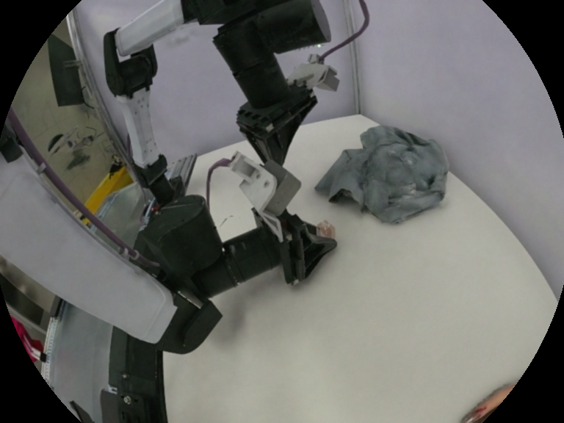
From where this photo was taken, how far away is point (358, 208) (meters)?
0.374 m
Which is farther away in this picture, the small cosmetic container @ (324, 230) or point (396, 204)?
point (396, 204)
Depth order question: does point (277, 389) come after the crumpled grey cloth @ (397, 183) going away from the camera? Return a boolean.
false
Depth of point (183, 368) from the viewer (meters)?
0.206 m
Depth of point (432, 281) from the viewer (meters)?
0.233 m
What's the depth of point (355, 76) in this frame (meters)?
0.662 m
